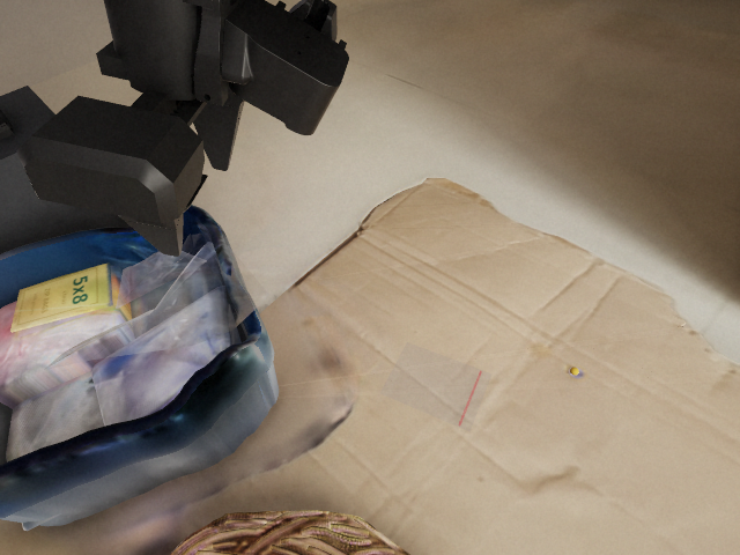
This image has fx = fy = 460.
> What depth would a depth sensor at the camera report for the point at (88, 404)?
36.8 centimetres
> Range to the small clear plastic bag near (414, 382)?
38.7 centimetres
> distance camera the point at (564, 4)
87.2 centimetres
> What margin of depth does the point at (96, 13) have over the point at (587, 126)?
49.8 centimetres
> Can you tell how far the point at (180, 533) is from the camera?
33.3 centimetres
